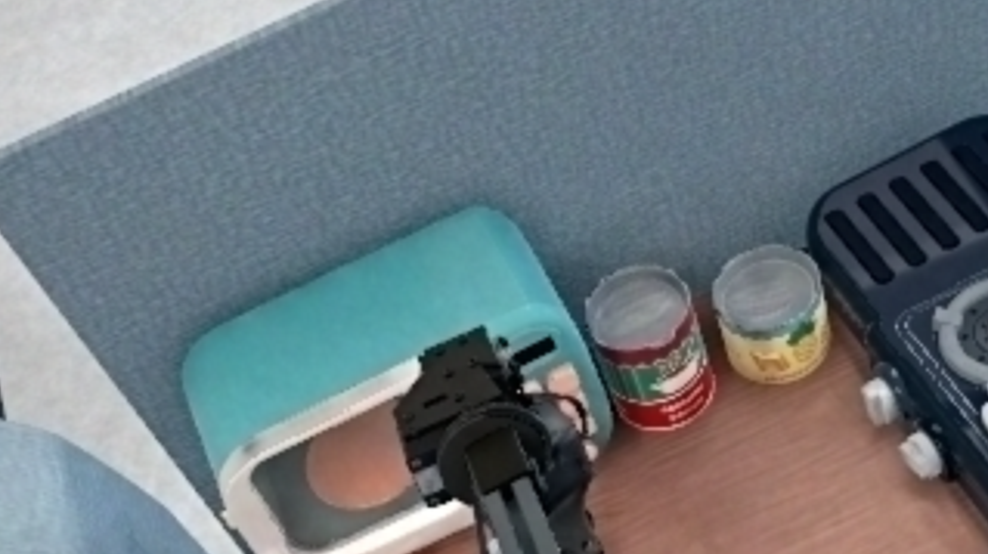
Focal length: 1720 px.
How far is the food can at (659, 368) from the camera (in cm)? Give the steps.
Real size ≈ 10.3 cm
Edge pixels: (621, 269), (681, 423)
Apparent size = √((681 - 621)² + (423 - 269)²) = 165 px
Depth = focal length × real size / apparent size = 1720 × 10.3 / 165 = 107.4 cm
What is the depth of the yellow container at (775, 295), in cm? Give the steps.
Real size ≈ 8.6 cm
Edge pixels: (758, 247), (785, 383)
Apparent size = √((785 - 758)² + (383 - 247)²) = 139 px
Depth = focal length × real size / apparent size = 1720 × 8.6 / 139 = 106.4 cm
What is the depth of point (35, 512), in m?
1.055
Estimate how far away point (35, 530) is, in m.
1.045
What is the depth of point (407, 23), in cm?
91.4
